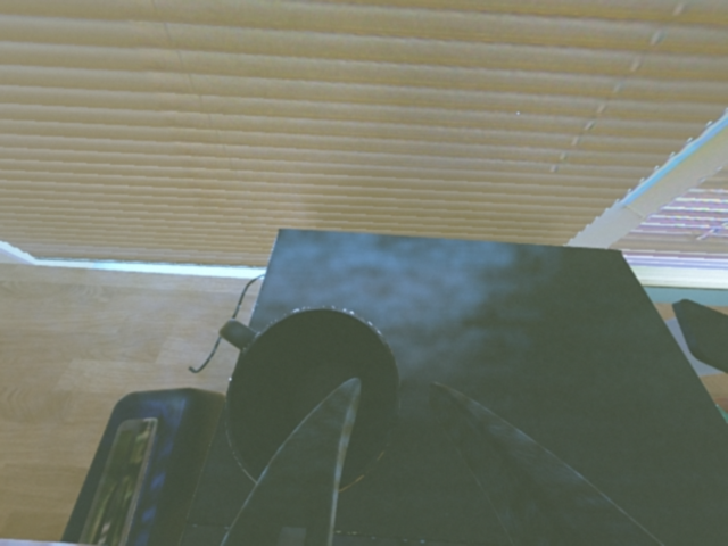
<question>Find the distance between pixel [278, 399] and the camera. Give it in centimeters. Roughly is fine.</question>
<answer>~18 centimeters</answer>
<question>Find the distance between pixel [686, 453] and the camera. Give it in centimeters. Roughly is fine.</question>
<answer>~19 centimeters</answer>
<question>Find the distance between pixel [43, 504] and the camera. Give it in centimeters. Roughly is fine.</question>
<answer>~35 centimeters</answer>
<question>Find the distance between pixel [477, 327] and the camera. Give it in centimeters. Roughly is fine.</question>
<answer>~24 centimeters</answer>
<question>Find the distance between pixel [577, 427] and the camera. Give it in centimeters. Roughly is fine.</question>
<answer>~20 centimeters</answer>
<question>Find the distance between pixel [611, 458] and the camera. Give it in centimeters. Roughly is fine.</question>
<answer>~19 centimeters</answer>
